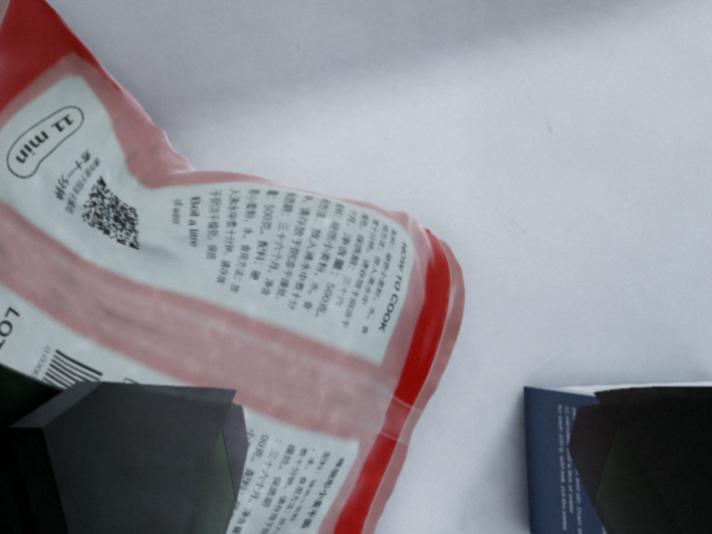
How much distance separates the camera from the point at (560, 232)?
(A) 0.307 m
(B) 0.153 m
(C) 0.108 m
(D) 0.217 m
A
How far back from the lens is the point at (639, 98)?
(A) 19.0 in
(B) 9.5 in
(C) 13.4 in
C
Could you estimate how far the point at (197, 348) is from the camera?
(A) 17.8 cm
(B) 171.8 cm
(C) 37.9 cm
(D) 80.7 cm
A
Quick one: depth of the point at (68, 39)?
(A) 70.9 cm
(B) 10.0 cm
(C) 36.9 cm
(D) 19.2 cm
D
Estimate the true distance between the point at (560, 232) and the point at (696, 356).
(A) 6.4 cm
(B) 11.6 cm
B
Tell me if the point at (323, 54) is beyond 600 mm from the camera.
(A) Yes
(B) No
B
